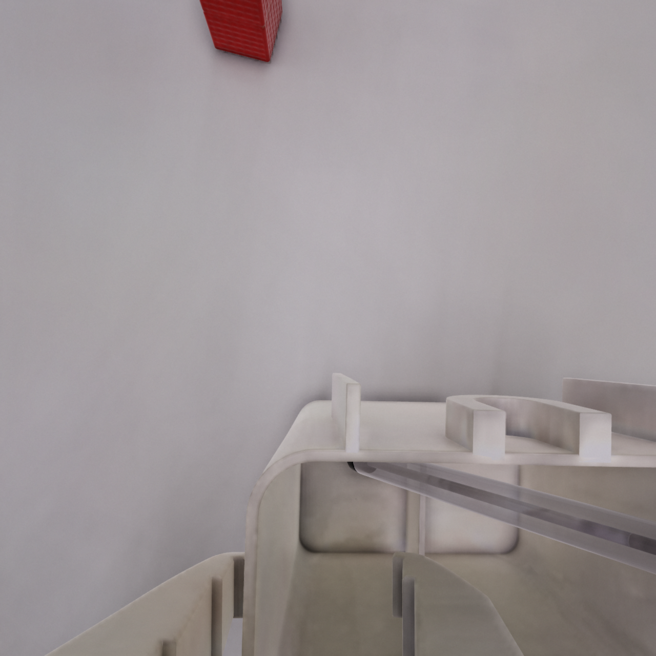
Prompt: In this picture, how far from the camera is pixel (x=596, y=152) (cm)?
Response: 18.1 cm.

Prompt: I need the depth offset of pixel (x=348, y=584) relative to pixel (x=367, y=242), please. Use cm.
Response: -2.7 cm.

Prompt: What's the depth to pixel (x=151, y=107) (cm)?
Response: 17.5 cm.

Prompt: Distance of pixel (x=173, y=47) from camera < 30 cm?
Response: Yep.

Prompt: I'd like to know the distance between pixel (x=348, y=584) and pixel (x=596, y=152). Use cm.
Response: 17.1 cm.

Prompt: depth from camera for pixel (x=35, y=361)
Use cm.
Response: 17.1 cm.

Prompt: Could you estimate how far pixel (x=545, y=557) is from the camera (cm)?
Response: 15.5 cm.

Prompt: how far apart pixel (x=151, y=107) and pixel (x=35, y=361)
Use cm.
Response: 9.7 cm.

